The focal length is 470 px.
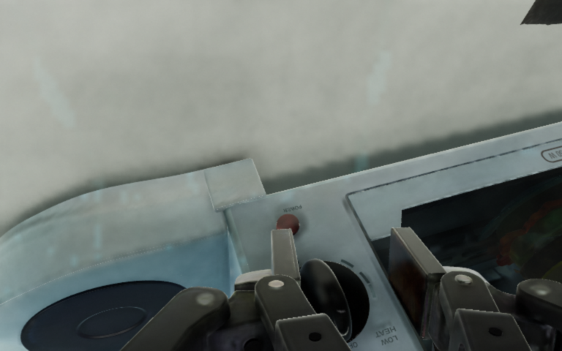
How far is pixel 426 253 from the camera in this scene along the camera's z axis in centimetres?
14.9

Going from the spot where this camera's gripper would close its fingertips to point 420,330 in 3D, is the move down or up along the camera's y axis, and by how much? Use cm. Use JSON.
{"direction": "down", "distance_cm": 1.8}

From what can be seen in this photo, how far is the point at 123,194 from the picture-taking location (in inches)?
8.75

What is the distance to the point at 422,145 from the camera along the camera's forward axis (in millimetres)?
297

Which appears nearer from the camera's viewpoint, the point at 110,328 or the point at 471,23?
the point at 471,23

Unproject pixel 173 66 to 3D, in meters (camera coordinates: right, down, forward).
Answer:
(-0.044, -0.044, 0.192)

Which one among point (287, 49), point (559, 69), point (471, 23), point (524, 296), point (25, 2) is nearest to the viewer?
point (524, 296)

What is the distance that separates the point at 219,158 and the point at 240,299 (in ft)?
0.411

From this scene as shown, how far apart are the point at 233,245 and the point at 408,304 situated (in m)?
0.089

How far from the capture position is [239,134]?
0.235 metres

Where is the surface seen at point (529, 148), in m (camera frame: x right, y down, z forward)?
(0.133, -0.015, 0.255)

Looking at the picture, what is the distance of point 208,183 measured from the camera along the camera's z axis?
23.1cm

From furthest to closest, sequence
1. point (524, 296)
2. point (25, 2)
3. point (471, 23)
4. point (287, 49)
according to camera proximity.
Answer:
point (471, 23) > point (287, 49) > point (25, 2) > point (524, 296)

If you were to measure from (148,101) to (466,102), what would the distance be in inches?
7.12

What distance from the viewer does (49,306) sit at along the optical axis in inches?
8.54

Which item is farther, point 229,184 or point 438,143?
point 438,143

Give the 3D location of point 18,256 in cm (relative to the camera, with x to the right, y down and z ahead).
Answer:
(-11.7, 3.6, 21.3)

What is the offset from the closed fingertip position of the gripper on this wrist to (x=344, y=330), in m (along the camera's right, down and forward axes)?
(0.003, 0.030, 0.006)

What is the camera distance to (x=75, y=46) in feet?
0.566

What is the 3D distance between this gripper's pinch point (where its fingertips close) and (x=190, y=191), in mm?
87

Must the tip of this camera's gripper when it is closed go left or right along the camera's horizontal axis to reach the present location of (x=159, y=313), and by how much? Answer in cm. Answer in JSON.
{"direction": "left", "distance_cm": 5.0}

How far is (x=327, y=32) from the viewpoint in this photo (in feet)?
0.672

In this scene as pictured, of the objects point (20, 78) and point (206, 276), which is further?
point (206, 276)

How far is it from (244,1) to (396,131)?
0.132 metres

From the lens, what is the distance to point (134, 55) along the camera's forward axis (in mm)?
183

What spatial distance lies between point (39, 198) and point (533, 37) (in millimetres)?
264

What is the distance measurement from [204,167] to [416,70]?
0.119 metres
